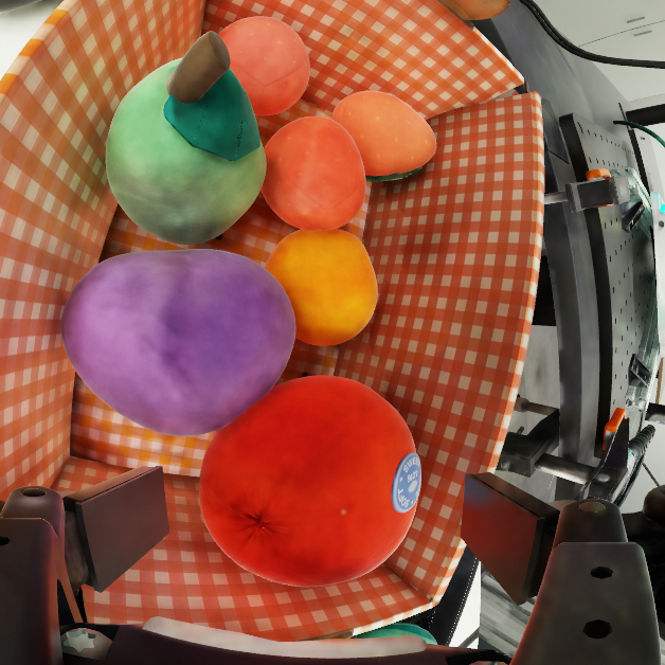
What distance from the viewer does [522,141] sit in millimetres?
124

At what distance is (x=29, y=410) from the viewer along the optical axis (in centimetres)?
7.8

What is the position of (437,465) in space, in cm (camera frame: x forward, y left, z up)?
(12.7, -4.3, -5.5)

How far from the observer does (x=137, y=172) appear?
71mm

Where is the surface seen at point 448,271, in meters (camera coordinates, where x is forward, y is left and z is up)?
(0.144, -0.052, 0.027)

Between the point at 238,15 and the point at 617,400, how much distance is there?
39.5 centimetres

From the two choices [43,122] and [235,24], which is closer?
[43,122]

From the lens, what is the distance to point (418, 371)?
0.473ft

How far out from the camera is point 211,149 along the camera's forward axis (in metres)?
0.07

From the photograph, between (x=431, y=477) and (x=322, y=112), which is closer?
(x=431, y=477)

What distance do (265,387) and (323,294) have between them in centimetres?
4.0

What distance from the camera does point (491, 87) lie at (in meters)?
0.13

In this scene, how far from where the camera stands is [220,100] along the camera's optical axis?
6.9 cm

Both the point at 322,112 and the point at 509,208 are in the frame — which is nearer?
the point at 509,208

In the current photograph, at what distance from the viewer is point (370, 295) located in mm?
131

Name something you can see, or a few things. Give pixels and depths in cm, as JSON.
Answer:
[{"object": "round red toy fruit", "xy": [329, 515], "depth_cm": 8.1}, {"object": "red plush fruit", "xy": [327, 160], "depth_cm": 11.5}, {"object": "purple oval toy", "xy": [130, 316], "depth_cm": 7.9}]

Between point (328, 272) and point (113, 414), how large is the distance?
11.2cm

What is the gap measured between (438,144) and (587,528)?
0.18 meters
